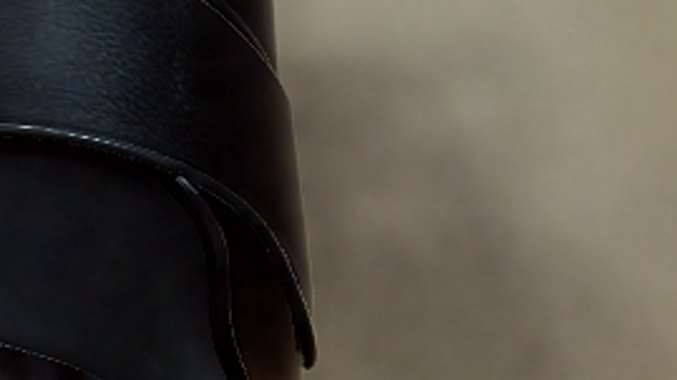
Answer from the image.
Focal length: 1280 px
[request] So how far away from us is the surface at column 607, row 323 in this picture?
[reply] 13.6 in
[request] Which has the larger depth value, the surface at column 464, row 31 or the surface at column 207, row 89?
[reply] the surface at column 464, row 31
[request] What's the distance to the surface at column 242, row 182 from the camera position?
[reply] 4.8 in
[request] Depth estimate for the surface at column 509, row 59, please.
[reply] 13.7 in
[request] How far back from the lens is the surface at column 537, row 232?
[reply] 13.6 in
[request] I'd like the distance from the camera to the surface at column 539, row 298.
[reply] 13.6 in
